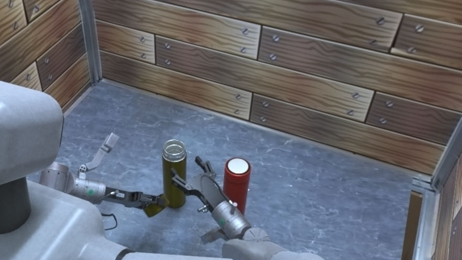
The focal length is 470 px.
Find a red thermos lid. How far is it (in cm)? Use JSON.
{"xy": [237, 169], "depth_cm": 117.6}
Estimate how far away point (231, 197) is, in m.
1.221
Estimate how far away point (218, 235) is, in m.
1.134
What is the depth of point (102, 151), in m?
1.159
